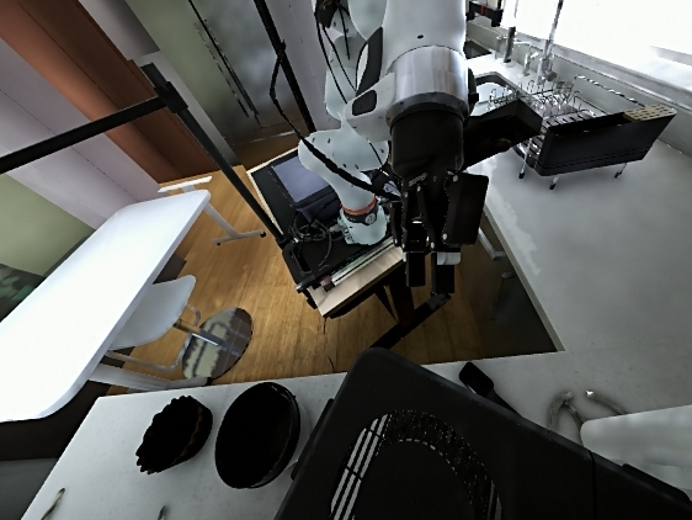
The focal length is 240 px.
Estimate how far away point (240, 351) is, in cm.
155.6
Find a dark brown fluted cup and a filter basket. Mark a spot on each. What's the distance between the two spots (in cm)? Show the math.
Dark brown fluted cup: pixel (192, 419), depth ≈ 52.7 cm
Filter basket: pixel (245, 430), depth ≈ 45.5 cm
Difference in the image plane ≈ 16.2 cm
Depth difference = 52.7 − 45.5 = 7.2 cm
Straight-line distance = √(difference in the image plane² + depth difference²) = √(16.2² + 7.2²) = 17.7 cm
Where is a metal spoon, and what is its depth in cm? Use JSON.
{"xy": [58, 494], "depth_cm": 48.3}
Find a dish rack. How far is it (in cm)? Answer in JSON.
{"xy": [554, 148], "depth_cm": 65.2}
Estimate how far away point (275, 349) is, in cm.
153.5
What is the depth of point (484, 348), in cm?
116.5
